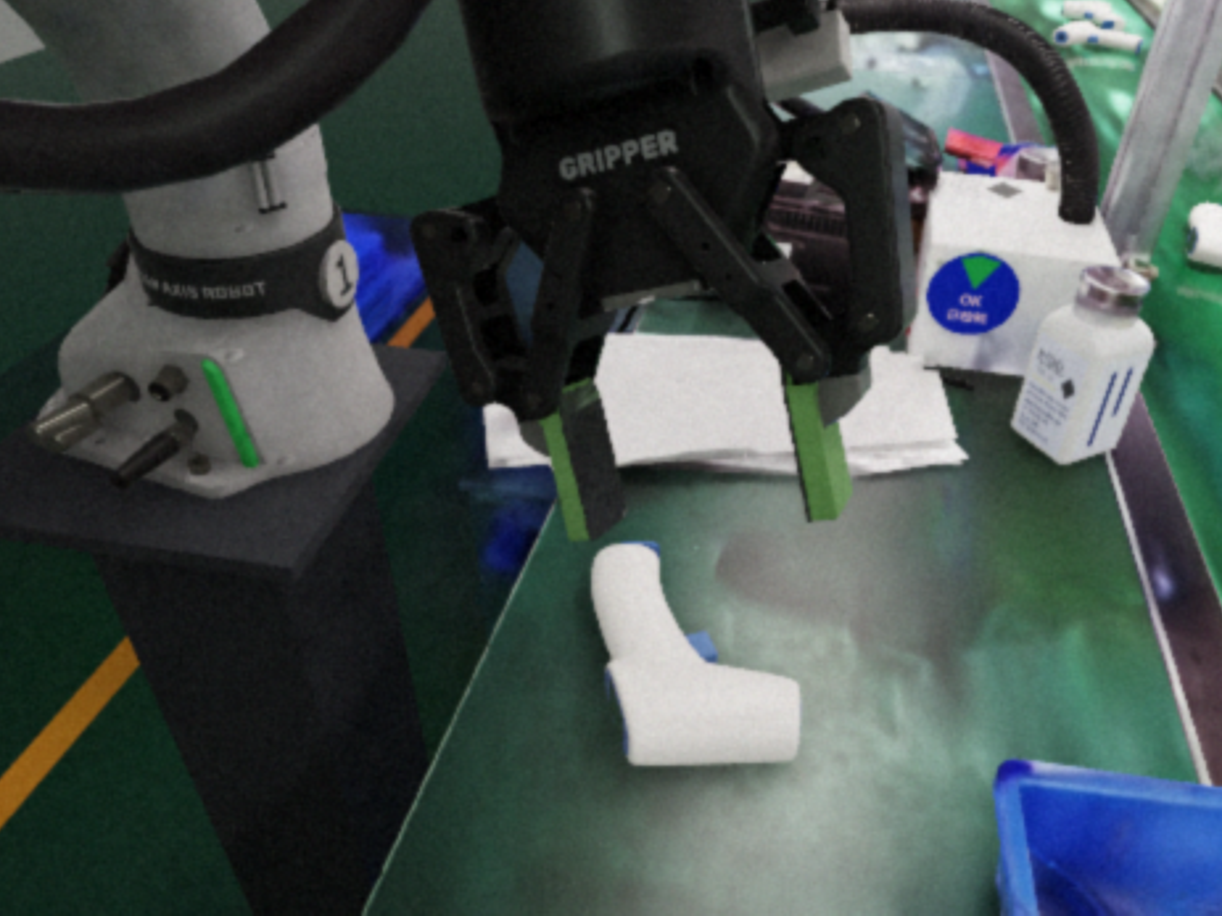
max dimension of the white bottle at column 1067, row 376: 9.7 centimetres
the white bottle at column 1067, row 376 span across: 6.9 centimetres
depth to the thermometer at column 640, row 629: 46.5 centimetres
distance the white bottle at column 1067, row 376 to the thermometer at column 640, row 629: 33.1 centimetres
